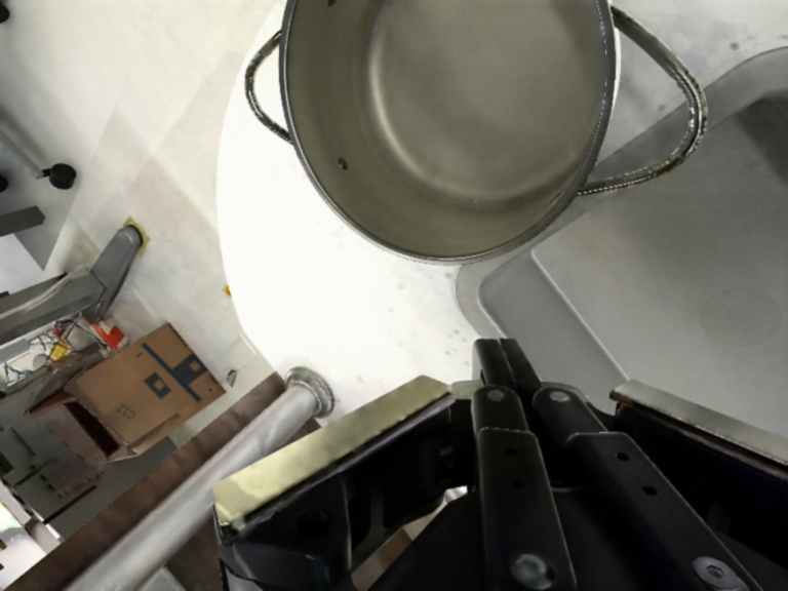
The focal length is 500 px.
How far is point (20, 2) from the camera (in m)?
1.22
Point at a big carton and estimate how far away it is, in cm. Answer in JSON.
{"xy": [102, 420], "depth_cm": 126.7}
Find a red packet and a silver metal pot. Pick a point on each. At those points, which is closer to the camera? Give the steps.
Red packet: at (115, 339), depth ≈ 163.8 cm
Silver metal pot: at (511, 150), depth ≈ 23.2 cm
Comparison: 23.2 < 163.8
Closer to the camera: silver metal pot
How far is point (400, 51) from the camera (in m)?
0.24
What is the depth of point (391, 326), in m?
0.32
